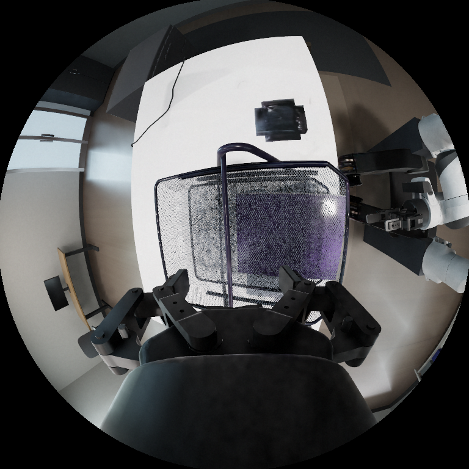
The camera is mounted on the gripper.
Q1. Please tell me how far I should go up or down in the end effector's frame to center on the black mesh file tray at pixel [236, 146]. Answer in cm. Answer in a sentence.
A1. The up/down offset of the black mesh file tray at pixel [236, 146] from the tool axis, in the gripper frame, is 13.4 cm up.

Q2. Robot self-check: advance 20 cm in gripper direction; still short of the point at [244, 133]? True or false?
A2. true

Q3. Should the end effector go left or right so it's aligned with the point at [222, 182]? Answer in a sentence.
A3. To reach the point at [222, 182], the hand has to go left.

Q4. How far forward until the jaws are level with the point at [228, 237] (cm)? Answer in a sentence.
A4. Counting only the direction the gripper points, the point at [228, 237] is ahead of the jaw tips by 7.1 cm.

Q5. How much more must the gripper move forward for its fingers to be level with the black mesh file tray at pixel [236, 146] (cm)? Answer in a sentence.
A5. In the pointing direction, the distance still to close between the jaws and the black mesh file tray at pixel [236, 146] is 3.9 cm.

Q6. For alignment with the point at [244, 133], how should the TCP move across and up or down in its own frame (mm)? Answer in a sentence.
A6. The sideways and vertical offset from the gripper's axis to the point at [244, 133] is 35 mm right and 284 mm up.

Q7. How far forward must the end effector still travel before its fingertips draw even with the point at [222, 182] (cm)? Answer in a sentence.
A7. The fingertips would draw even with the point at [222, 182] after a forward move of 6.9 cm.

